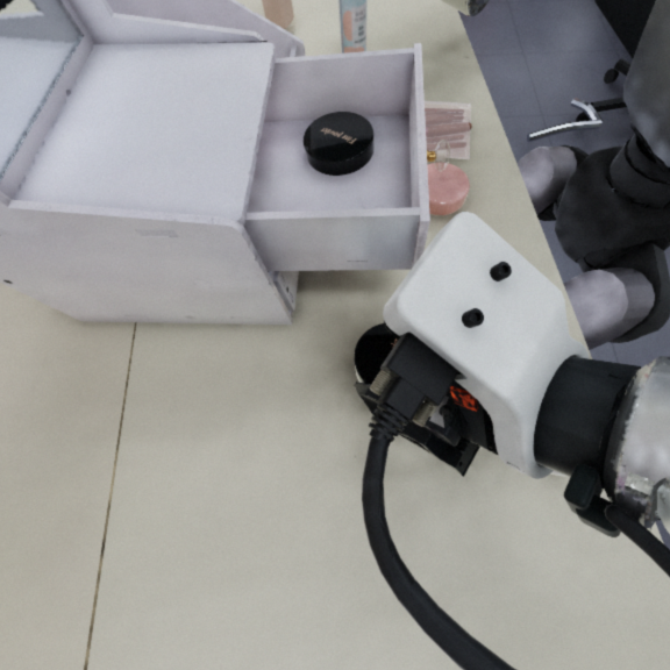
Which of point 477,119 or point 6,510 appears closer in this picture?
point 6,510

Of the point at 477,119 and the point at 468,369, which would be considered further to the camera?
the point at 477,119

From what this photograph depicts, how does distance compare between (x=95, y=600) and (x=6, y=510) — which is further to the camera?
(x=6, y=510)

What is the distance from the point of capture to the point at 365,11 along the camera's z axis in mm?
347

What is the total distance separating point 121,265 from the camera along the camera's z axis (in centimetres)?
20.2

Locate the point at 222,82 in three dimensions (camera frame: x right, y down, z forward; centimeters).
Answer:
(-6.8, -16.1, 21.1)

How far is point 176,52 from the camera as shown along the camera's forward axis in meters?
0.227

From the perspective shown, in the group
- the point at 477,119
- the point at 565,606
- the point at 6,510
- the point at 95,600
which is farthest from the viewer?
the point at 477,119

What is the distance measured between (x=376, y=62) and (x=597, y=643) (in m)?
0.405

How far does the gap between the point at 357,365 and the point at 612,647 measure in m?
0.237

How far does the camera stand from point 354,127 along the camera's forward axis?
0.230 meters

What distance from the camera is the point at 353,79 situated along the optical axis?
22.8 centimetres

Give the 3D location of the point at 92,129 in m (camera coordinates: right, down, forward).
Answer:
(-0.143, -0.122, 0.204)

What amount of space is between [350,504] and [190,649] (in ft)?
0.435

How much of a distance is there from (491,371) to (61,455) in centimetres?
31.5

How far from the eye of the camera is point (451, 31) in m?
0.412

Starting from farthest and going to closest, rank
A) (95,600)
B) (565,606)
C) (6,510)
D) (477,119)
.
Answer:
(477,119) → (6,510) → (95,600) → (565,606)

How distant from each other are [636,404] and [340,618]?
212mm

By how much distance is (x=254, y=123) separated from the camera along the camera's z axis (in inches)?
7.60

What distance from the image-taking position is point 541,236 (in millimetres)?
279

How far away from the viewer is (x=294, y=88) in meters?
0.238

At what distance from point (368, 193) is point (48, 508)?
328 mm

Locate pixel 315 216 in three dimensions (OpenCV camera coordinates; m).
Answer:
(-0.008, -0.062, 0.167)
